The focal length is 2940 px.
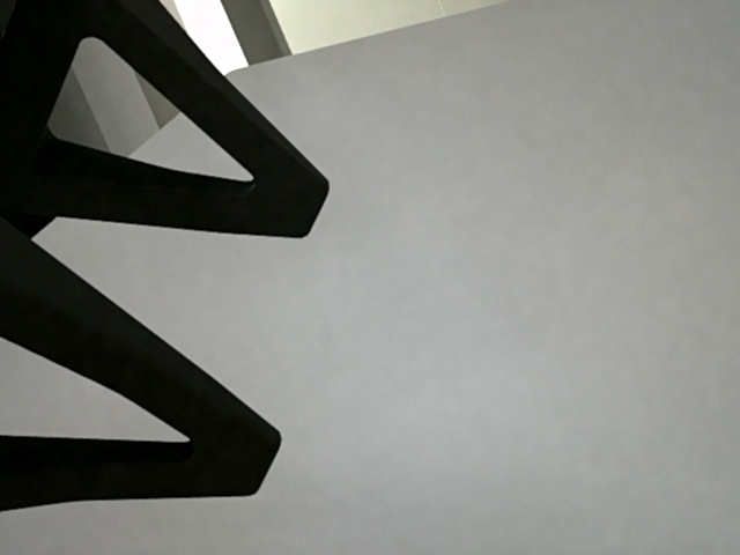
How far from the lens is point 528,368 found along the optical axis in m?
0.888

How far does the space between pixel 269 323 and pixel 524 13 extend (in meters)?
0.298

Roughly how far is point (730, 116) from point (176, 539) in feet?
0.910

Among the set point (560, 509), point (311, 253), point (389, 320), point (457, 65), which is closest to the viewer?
point (560, 509)

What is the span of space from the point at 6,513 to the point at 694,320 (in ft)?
0.779

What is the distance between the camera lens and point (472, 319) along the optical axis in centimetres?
94.6

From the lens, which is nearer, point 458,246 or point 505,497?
point 505,497

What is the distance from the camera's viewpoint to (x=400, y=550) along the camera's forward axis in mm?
802

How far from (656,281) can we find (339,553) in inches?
6.14

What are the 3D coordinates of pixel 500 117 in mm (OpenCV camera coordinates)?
(50, -62, 1142)

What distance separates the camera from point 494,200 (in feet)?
3.445

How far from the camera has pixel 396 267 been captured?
3.362 ft

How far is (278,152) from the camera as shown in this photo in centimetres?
60.8

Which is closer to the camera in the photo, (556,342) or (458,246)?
(556,342)

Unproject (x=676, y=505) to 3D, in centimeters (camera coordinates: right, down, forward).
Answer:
(7.9, 5.9, 75.9)

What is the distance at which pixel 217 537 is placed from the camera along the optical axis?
863mm

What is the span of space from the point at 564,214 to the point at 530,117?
0.418 ft

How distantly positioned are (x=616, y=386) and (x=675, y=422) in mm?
43

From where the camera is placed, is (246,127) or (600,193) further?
(600,193)

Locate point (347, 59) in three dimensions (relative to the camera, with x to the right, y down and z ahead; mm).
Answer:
(-10, -98, 1320)

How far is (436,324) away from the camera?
0.956m

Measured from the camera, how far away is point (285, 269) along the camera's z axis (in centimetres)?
107.2

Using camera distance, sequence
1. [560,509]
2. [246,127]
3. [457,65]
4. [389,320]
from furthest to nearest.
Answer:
[457,65], [389,320], [560,509], [246,127]
